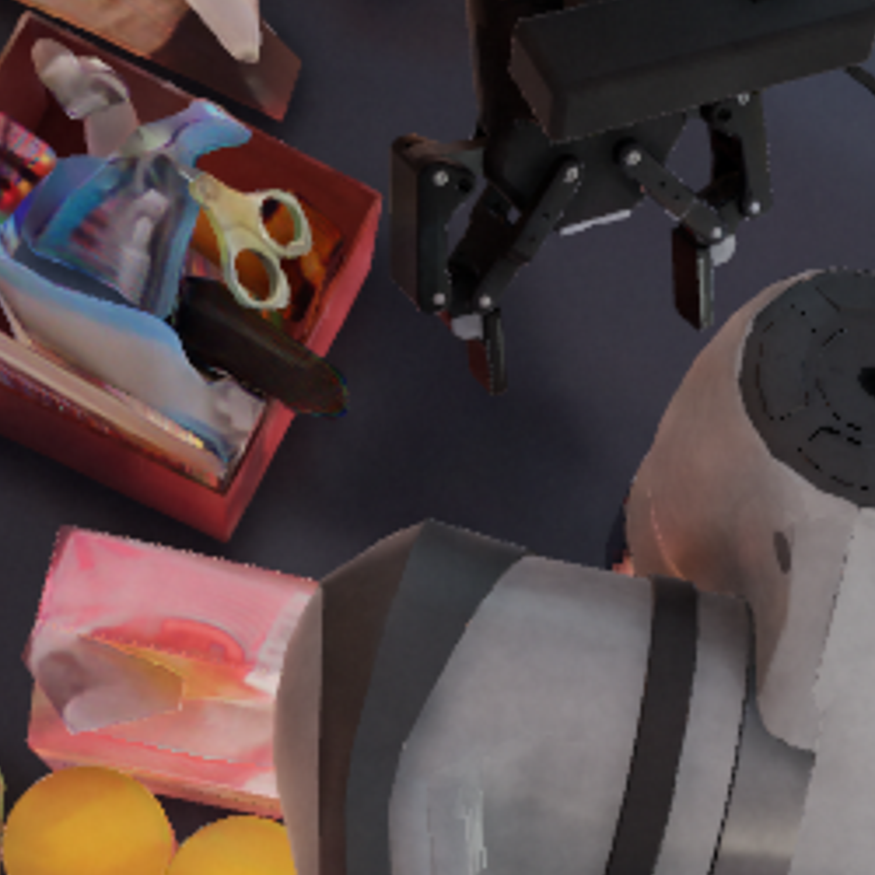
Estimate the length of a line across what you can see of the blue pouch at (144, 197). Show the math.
Actual size ≈ 6.4 cm
Endpoints: (60, 159), (195, 220)
Size in the image = sqrt((195 - 60)^2 + (220 - 159)^2) = 148 px
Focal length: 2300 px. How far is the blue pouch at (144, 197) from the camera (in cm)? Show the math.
Distance from the camera = focal length * actual size / size in the image = 2300 * 6.4 / 148 = 99.5 cm
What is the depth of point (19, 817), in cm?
93.8
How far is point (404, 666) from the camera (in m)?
0.554
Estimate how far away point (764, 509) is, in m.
0.567
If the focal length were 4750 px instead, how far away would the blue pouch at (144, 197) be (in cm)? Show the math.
Distance from the camera = focal length * actual size / size in the image = 4750 * 6.4 / 148 = 205.4 cm
